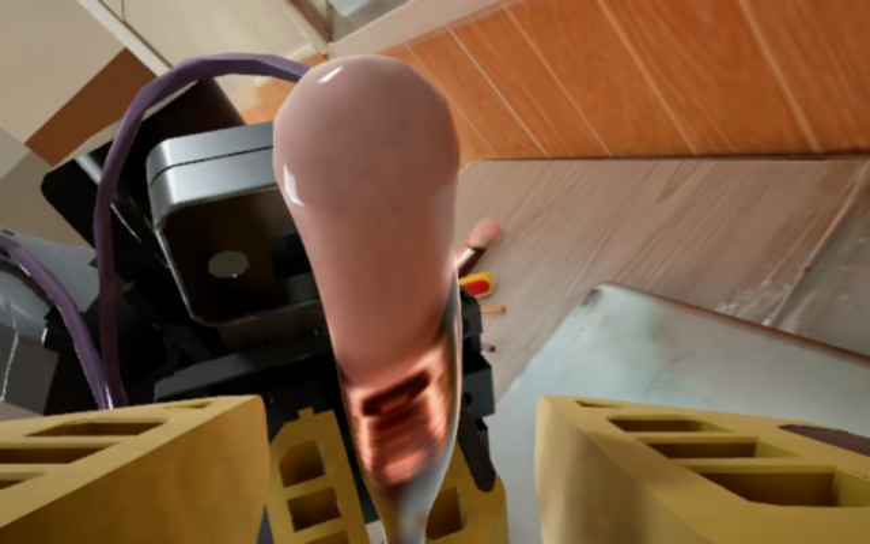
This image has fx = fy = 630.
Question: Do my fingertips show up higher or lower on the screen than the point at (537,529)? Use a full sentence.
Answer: The fingertips are higher in the shot.

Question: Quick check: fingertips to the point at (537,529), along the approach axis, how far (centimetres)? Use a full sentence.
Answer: The along-axis distance from the fingertips to the point at (537,529) works out to 13.5 cm.

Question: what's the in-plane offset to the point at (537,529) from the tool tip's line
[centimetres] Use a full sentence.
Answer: Aligning the claw with the point at (537,529) in the gripper's frame takes 4.8 cm to the right and 13.5 cm down.

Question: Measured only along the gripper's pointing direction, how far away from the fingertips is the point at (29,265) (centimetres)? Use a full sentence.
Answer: Only counting the approach direction, the point at (29,265) is forward of the fingertip plane by 15.8 cm.

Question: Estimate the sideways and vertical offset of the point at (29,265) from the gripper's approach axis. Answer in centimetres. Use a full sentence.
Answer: The sideways and vertical offset from the gripper's axis to the point at (29,265) is 15.7 cm to the left and 2.6 cm down.

